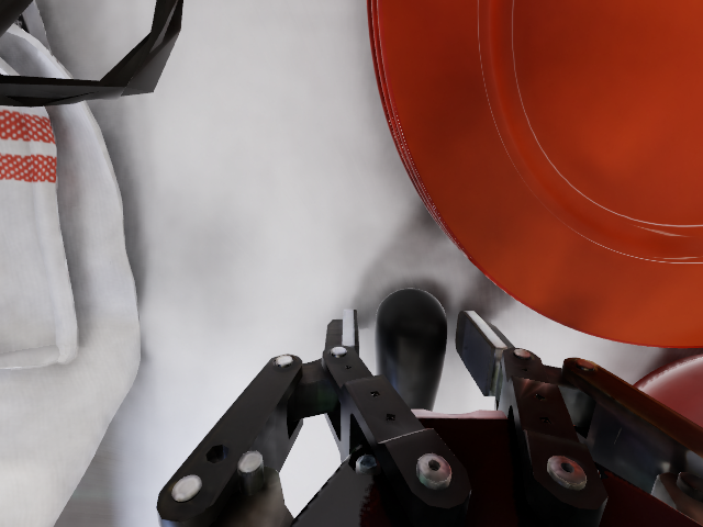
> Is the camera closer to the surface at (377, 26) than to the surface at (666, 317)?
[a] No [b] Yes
[b]
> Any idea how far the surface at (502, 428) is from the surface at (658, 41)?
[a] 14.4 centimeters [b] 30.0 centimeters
[a]
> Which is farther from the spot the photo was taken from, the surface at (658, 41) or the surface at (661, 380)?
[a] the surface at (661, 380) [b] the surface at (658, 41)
[a]
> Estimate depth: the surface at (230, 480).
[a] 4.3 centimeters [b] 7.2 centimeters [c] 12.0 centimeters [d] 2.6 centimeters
[b]
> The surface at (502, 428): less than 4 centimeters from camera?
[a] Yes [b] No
[b]
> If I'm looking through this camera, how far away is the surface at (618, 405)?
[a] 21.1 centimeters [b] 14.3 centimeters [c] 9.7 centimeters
[c]
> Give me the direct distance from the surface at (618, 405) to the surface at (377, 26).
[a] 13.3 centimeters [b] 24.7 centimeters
[a]
